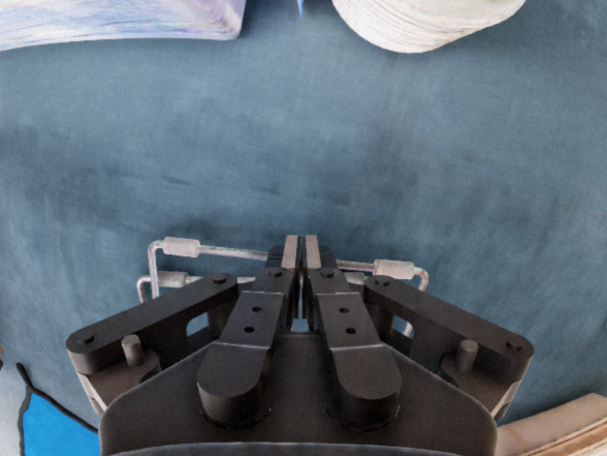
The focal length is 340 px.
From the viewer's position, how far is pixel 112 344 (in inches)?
2.94

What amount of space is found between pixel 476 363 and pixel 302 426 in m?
0.050

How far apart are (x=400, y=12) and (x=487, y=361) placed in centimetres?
10.7

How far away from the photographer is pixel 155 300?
0.096 m

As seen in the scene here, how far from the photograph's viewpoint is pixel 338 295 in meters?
0.093

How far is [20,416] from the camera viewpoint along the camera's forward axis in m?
0.259

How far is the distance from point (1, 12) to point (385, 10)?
0.134m

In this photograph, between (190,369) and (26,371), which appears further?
(26,371)

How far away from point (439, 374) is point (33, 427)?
0.435 meters

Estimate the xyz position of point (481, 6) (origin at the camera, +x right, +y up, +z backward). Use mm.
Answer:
(53, 65, -77)

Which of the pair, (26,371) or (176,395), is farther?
(26,371)

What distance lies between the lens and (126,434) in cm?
5.0

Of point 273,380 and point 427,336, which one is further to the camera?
point 427,336

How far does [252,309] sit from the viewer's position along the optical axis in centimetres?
8.6

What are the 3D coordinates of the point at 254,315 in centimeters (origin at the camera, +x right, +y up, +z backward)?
(-1.2, -2.2, -8.2)

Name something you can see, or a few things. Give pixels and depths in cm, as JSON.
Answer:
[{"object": "wire stand", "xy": [162, 278], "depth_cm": 18.2}]

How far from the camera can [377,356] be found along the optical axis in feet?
0.212

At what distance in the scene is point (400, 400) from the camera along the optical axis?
63 millimetres
